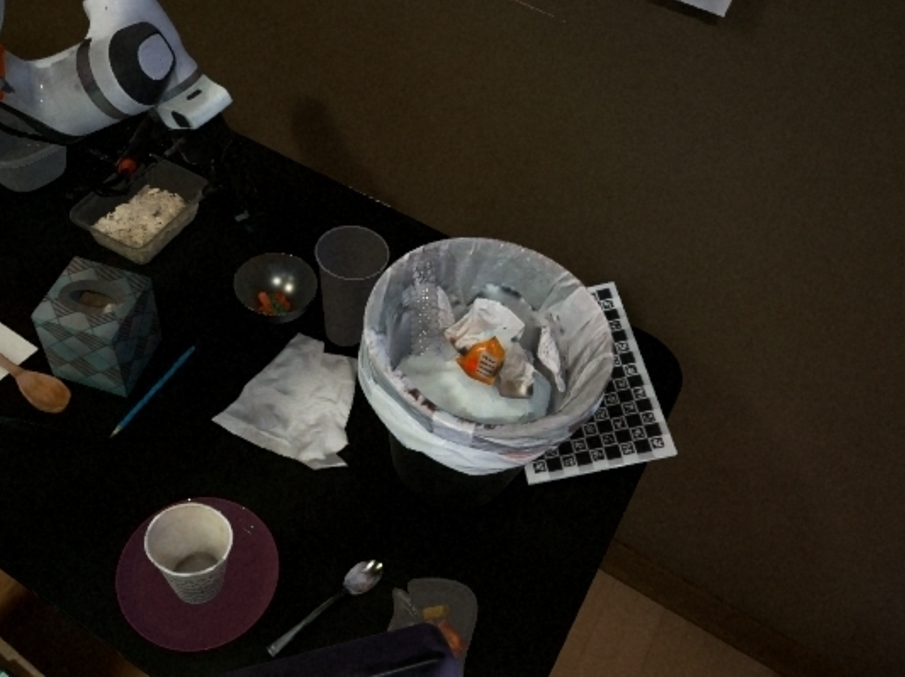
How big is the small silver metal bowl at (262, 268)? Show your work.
True span ≈ 12.1 cm
Opposite edges: (234, 288), (317, 288)
Span in the image = 317 − 234 = 83 px
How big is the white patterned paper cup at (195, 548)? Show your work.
True span ≈ 8.6 cm
Opposite edges: (162, 573), (229, 523)
Span in the image = √((229 − 162)² + (573 − 523)²) = 84 px
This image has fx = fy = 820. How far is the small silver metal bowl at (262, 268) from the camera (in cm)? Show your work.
Depth = focal length × true span ÷ span in the image = 820 × 12.1 ÷ 83 = 119.5 cm
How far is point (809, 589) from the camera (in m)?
1.494
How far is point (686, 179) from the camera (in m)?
1.073
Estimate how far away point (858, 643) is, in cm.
152.2
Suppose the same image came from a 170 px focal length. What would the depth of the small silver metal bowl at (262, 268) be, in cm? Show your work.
Depth = focal length × true span ÷ span in the image = 170 × 12.1 ÷ 83 = 24.8 cm
